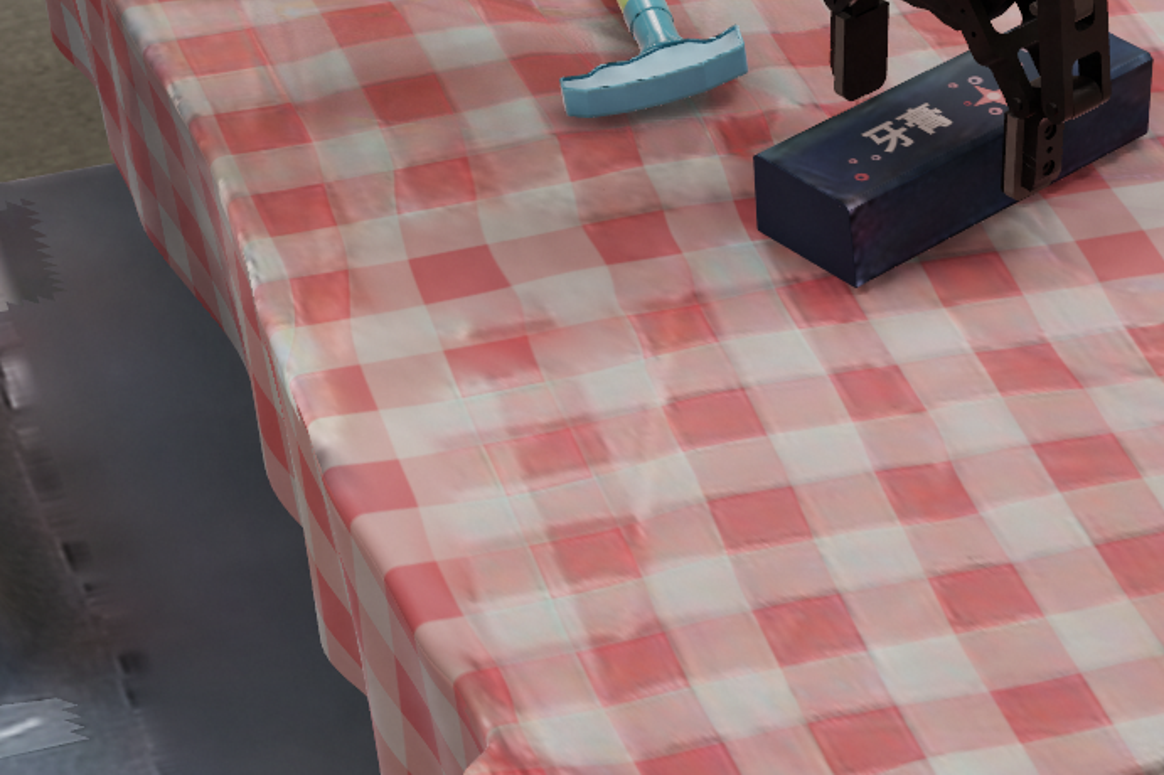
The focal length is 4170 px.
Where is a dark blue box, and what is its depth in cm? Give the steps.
Position in the image: (939, 128)
Opposite edges: (852, 106), (924, 250)
Span in the image = sqrt((924 - 852)^2 + (250 - 106)^2) = 161 px
True span ≈ 6.4 cm
Depth = focal length * true span / span in the image = 4170 * 6.4 / 161 = 165.8 cm
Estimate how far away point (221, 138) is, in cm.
162.2
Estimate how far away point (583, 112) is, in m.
1.634
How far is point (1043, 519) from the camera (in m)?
1.432
